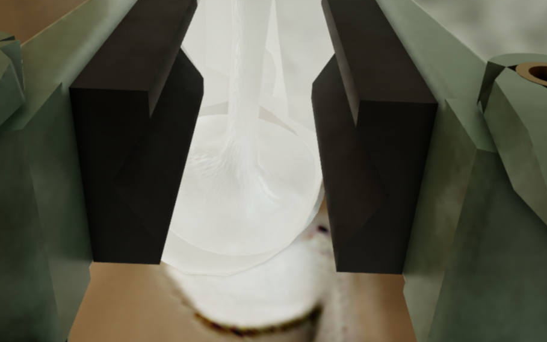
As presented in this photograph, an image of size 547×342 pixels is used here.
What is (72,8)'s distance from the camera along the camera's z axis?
12.6cm

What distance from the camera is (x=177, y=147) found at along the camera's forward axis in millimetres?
80

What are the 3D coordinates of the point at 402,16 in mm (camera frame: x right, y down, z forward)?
(17, -21, 77)

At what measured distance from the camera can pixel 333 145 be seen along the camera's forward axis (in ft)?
0.268

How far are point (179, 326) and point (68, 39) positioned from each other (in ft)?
0.386

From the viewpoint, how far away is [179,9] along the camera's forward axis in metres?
0.079

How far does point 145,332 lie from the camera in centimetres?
16.3

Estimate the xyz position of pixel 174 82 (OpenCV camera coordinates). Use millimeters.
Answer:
(-16, -14, 91)

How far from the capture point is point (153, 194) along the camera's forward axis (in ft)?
0.221

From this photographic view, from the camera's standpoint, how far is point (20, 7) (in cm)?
11.2

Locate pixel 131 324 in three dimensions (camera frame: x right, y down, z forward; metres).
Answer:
(-0.041, 0.044, 0.164)

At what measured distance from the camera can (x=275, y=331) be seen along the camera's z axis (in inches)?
6.50

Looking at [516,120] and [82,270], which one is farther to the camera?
[82,270]

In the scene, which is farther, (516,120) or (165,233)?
(165,233)

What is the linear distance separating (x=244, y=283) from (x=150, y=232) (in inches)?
4.43

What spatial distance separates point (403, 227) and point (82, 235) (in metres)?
0.034

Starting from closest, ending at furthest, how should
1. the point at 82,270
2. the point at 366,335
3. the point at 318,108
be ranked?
the point at 82,270 < the point at 318,108 < the point at 366,335

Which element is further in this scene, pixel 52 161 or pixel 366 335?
pixel 366 335

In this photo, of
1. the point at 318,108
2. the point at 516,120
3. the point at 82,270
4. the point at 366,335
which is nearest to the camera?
the point at 516,120

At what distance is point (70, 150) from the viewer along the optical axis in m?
0.055

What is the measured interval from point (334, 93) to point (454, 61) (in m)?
0.031

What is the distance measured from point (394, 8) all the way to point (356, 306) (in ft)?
0.358
